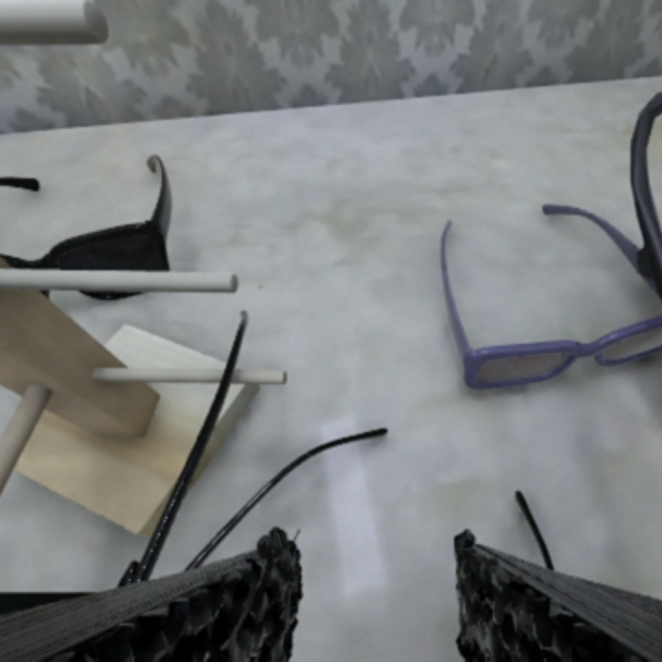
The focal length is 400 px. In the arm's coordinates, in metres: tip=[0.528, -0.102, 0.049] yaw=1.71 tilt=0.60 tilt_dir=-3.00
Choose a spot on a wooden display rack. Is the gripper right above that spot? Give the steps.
Wooden display rack: at (81, 438)
Where the gripper would land: (384, 587)
Offset right in the image ≈ -0.156 m
Offset up in the image ≈ 0.063 m
Image right, in the arm's axes = (cos(yaw), sin(yaw)) = (cos(1.71), sin(1.71)) = (-0.139, 0.990)
Image up, in the arm's axes = (-sin(yaw), cos(yaw)) = (-0.990, -0.139)
Move = offset right · image right + offset up · image up = -0.156 · (-0.139, 0.990) + 0.063 · (-0.990, -0.139) = (-0.041, -0.163) m
Target = tip + move = (0.528, -0.102) + (-0.041, -0.163) = (0.487, -0.265) m
Distance to move = √((-0.041)² + (-0.163)²) = 0.168 m
Lined up (within 0.02 m)? 0.168 ≥ 0.02, so no
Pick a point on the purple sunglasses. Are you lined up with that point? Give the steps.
Purple sunglasses: at (521, 361)
Where the gripper would land: (384, 587)
Offset right in the image ≈ 0.073 m
Offset up in the image ≈ 0.104 m
Image right, in the arm's axes = (cos(yaw), sin(yaw)) = (cos(1.71), sin(1.71)) = (-0.139, 0.990)
Image up, in the arm's axes = (-sin(yaw), cos(yaw)) = (-0.990, -0.139)
Move = offset right · image right + offset up · image up = 0.073 · (-0.139, 0.990) + 0.104 · (-0.990, -0.139) = (-0.113, 0.058) m
Target = tip + move = (0.528, -0.102) + (-0.113, 0.058) = (0.415, -0.044) m
Distance to move = √((-0.113)² + 0.058²) = 0.127 m
Lined up (within 0.02 m)? 0.127 ≥ 0.02, so no
